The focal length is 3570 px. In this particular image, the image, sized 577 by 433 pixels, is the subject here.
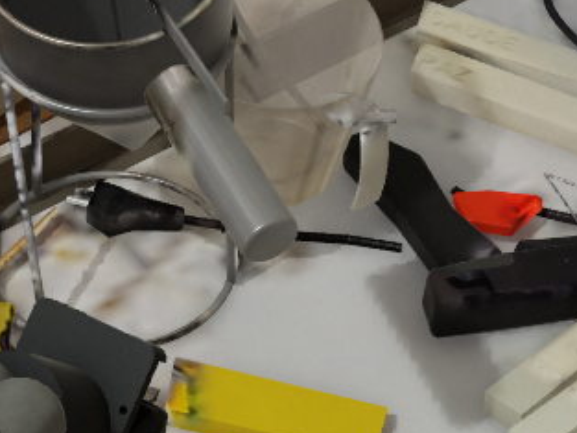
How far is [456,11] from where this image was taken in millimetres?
2031

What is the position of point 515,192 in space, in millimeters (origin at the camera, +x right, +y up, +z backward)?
(124, 13, -1952)

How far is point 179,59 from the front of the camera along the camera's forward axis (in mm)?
1733

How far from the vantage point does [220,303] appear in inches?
74.17

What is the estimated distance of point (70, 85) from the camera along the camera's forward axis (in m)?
1.738

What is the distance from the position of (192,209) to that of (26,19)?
173mm

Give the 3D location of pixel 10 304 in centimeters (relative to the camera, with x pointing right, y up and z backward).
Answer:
(-14.5, -4.6, -186.8)

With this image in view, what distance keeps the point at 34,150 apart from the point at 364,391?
227mm

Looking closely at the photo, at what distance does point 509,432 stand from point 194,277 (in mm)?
205

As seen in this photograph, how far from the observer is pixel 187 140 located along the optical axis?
1667 mm

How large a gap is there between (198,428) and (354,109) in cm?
18.5

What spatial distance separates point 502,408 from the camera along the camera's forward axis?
1.818m

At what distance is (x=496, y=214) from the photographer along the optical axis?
191.6cm

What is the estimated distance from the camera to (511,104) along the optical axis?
197.9 cm
